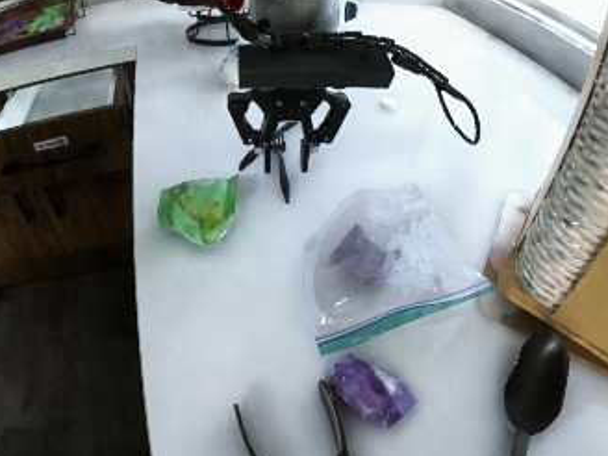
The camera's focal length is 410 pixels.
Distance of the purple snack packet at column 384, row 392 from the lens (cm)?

29.0

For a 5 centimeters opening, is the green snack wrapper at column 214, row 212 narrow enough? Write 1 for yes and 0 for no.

0

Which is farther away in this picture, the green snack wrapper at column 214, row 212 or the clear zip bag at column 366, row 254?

green snack wrapper

